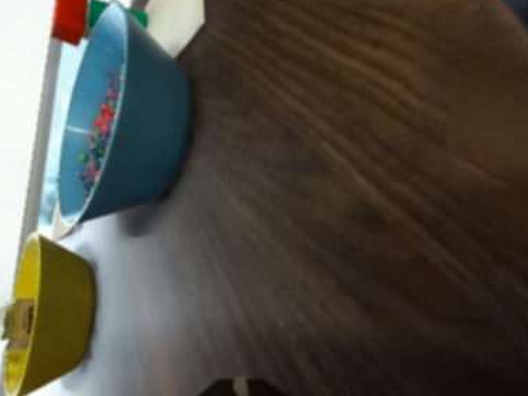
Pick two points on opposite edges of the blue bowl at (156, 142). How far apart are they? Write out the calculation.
Physical span ≈ 13.3 cm
Edges: (109, 214), (146, 29)
Span in pixels = sqrt((146 - 109)^2 + (214 - 29)^2) = 189 px
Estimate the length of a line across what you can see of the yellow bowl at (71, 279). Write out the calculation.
Physical span ≈ 13.8 cm
Edges: (44, 385), (62, 246)
Span in pixels = sqrt((62 - 44)^2 + (385 - 246)^2) = 140 px
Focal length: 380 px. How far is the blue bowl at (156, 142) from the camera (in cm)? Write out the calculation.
Distance from the camera = focal length * physical span / span in pixels = 380 * 13.3 / 189 = 26.7 cm
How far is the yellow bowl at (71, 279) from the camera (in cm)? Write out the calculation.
Distance from the camera = focal length * physical span / span in pixels = 380 * 13.8 / 140 = 37.5 cm
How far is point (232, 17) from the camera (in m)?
0.27
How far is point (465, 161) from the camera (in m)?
0.12
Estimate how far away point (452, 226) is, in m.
0.12
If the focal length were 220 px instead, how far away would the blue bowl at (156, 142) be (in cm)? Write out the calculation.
Distance from the camera = focal length * physical span / span in pixels = 220 * 13.3 / 189 = 15.5 cm
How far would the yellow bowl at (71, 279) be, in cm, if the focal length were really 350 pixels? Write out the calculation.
Distance from the camera = focal length * physical span / span in pixels = 350 * 13.8 / 140 = 34.5 cm
